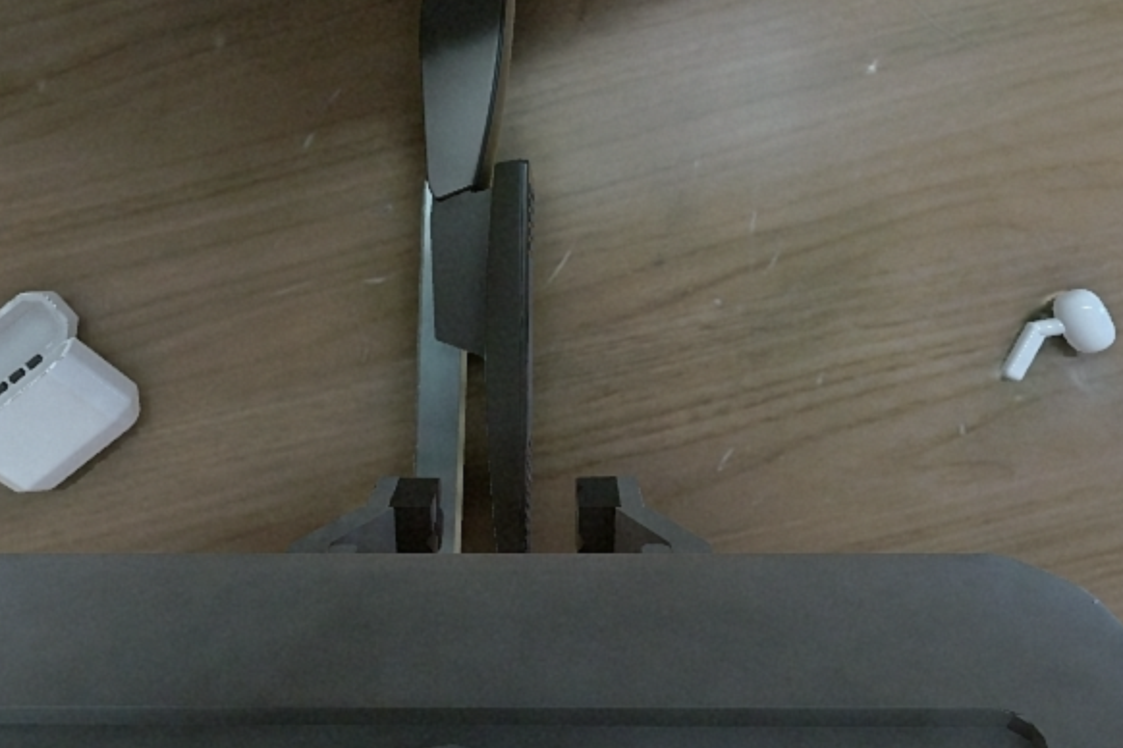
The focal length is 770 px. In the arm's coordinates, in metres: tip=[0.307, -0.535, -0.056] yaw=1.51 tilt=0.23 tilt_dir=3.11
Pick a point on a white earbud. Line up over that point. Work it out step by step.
White earbud: at (1085, 313)
Where the gripper would land: (517, 461)
Gap right in the image ≈ 0.186 m
Gap up in the image ≈ 0.044 m
Image right, in the arm's axes = (cos(yaw), sin(yaw)) = (cos(1.51), sin(1.51)) = (0.061, 0.998)
Image up, in the arm's axes = (-sin(yaw), cos(yaw)) = (-0.998, 0.061)
Move = gap right · image right + gap up · image up = 0.186 · (0.061, 0.998) + 0.044 · (-0.998, 0.061) = (-0.033, 0.188) m
New position = tip + move = (0.307, -0.535) + (-0.033, 0.188) = (0.274, -0.347) m
Length of the move = √((-0.033)² + 0.188²) = 0.191 m
Lined up before moving (within 0.02 m)? 0.191 ≥ 0.02, so no
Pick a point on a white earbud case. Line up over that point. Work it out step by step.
White earbud case: at (78, 401)
Where the gripper would land: (517, 461)
Gap right in the image ≈ -0.141 m
Gap up in the image ≈ 0.014 m
Image right, in the arm's axes = (cos(yaw), sin(yaw)) = (cos(1.51), sin(1.51)) = (0.061, 0.998)
Image up, in the arm's axes = (-sin(yaw), cos(yaw)) = (-0.998, 0.061)
Move = gap right · image right + gap up · image up = -0.141 · (0.061, 0.998) + 0.014 · (-0.998, 0.061) = (-0.023, -0.140) m
New position = tip + move = (0.307, -0.535) + (-0.023, -0.140) = (0.284, -0.675) m
Length of the move = √((-0.023)² + (-0.140)²) = 0.142 m
Lined up before moving (within 0.02 m)? 0.142 ≥ 0.02, so no
